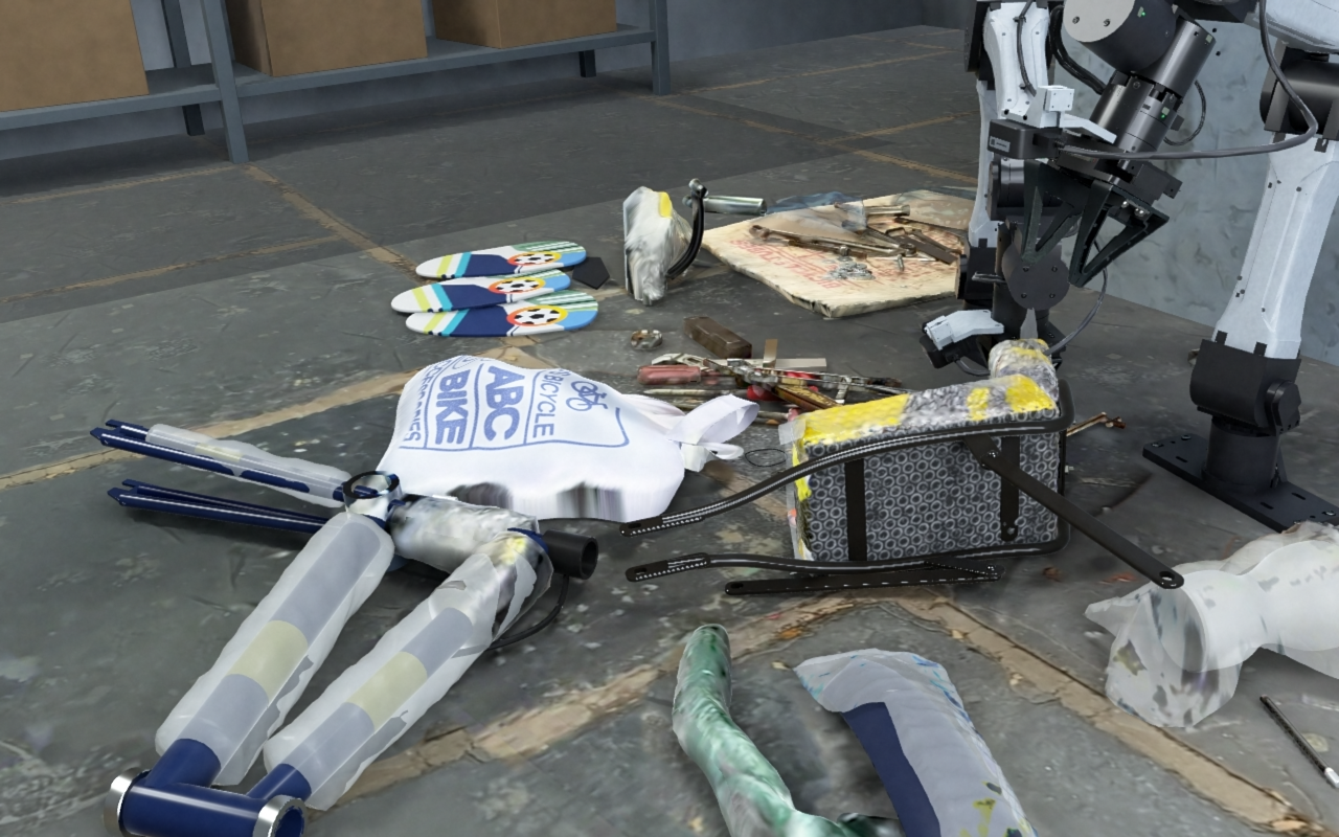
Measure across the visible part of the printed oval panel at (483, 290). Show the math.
Actual size ≈ 26.3 cm
Edges: (391, 302), (569, 280)
Size in the image = √((569 - 391)² + (302 - 280)²) = 179 px
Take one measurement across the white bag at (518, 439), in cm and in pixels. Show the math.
Actual size ≈ 31.5 cm
Edges: (395, 421), (702, 467)
Size in the image = √((702 - 395)² + (467 - 421)²) = 310 px
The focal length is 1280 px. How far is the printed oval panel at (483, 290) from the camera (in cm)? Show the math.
Distance from the camera = focal length · actual size / size in the image = 1280 · 26.3 / 179 = 188.1 cm
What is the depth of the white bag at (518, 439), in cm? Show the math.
Distance from the camera = focal length · actual size / size in the image = 1280 · 31.5 / 310 = 130.1 cm
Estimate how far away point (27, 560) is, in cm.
123.4
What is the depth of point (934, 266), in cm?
190.8
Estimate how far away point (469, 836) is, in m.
0.86
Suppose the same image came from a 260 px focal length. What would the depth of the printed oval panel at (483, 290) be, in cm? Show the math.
Distance from the camera = focal length · actual size / size in the image = 260 · 26.3 / 179 = 38.2 cm
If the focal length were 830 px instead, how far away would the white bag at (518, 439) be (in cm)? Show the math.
Distance from the camera = focal length · actual size / size in the image = 830 · 31.5 / 310 = 84.3 cm
